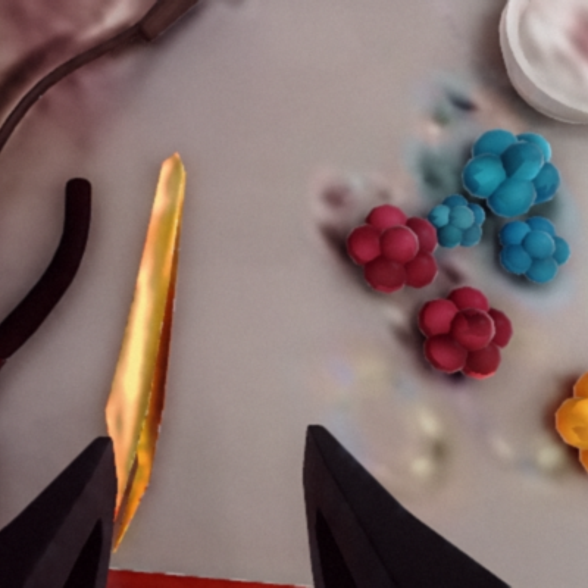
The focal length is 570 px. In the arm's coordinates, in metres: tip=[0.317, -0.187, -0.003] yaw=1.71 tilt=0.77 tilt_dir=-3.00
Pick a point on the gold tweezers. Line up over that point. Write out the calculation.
Gold tweezers: at (130, 393)
Spot straight below the gripper: (212, 453)
Gap right in the picture: about -0.025 m
Gap up in the picture: about 0.018 m
Picture right, in the arm's axes = (cos(yaw), sin(yaw)) = (cos(1.71), sin(1.71)) = (-0.139, 0.990)
Picture up, in the arm's axes = (-sin(yaw), cos(yaw)) = (-0.990, -0.139)
Move = gap right * picture right + gap up * picture up = -0.025 * (-0.139, 0.990) + 0.018 * (-0.990, -0.139) = (-0.014, -0.027) m
Target = tip + move = (0.317, -0.187) + (-0.014, -0.027) = (0.303, -0.214) m
Length of the move = sqrt((-0.014)^2 + (-0.027)^2) = 0.030 m
Lined up to begin with (within 0.02 m)? 0.030 >= 0.02, so no
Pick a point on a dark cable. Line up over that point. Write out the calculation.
Dark cable: at (156, 21)
Spot straight below the gripper: (212, 453)
Gap right in the picture: about -0.020 m
Gap up in the picture: about 0.144 m
Picture right, in the arm's axes = (cos(yaw), sin(yaw)) = (cos(1.71), sin(1.71)) = (-0.139, 0.990)
Picture up, in the arm's axes = (-sin(yaw), cos(yaw)) = (-0.990, -0.139)
Move = gap right * picture right + gap up * picture up = -0.020 * (-0.139, 0.990) + 0.144 * (-0.990, -0.139) = (-0.140, -0.040) m
Target = tip + move = (0.317, -0.187) + (-0.140, -0.040) = (0.177, -0.227) m
Length of the move = sqrt((-0.140)^2 + (-0.040)^2) = 0.146 m
Lined up to begin with (within 0.02 m)? 0.146 >= 0.02, so no
